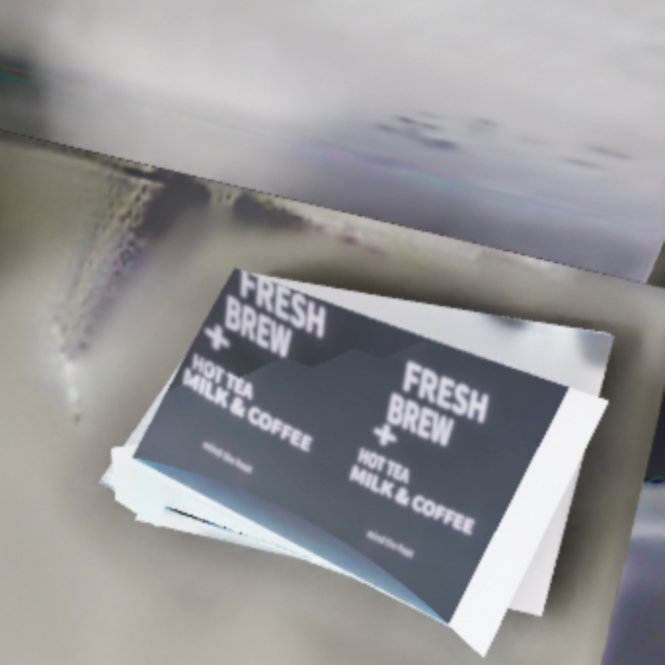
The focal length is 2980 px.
**Question:** What's the range from the camera to the surface at <307, 116> (cm)?
**Answer:** 76.3 centimetres

**Question:** how far is it the surface at <385, 195> to the surface at <648, 197>
Answer in cm.
**Answer:** 9.7 centimetres

**Question:** i need the depth for the surface at <73, 623>
Answer in cm.
**Answer:** 74.7 centimetres

**Question:** So how far away from us is the surface at <648, 197> in this picture (cm)?
**Answer:** 75.5 centimetres

